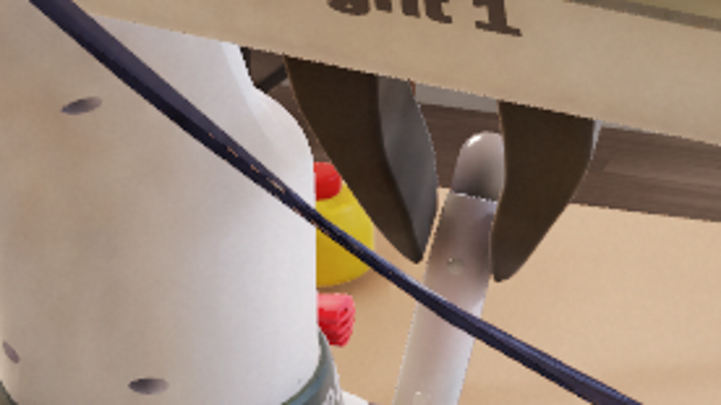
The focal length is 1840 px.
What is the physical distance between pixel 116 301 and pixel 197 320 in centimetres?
2.6

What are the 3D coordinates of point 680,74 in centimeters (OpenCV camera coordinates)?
(5.6, -2.2, 32.1)

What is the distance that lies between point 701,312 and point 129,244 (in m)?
0.483

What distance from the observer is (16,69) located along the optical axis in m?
0.508

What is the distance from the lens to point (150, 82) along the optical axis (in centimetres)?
24.4

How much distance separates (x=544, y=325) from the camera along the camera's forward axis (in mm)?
965

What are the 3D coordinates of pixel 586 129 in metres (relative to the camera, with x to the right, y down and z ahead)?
(0.044, -0.014, 0.361)

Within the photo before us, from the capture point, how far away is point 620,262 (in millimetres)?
1033

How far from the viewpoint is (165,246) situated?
56.7 cm

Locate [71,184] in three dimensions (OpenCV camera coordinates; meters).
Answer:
(-0.085, -0.005, 0.552)

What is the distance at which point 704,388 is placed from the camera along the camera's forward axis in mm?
899

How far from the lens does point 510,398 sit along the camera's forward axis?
894mm

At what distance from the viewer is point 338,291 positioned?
100.7 centimetres

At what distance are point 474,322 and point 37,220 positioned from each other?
0.343 metres

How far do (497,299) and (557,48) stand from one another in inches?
26.54

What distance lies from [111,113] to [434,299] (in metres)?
0.301

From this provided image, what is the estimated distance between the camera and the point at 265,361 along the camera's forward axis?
1.973 ft

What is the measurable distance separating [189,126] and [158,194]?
31.5 centimetres
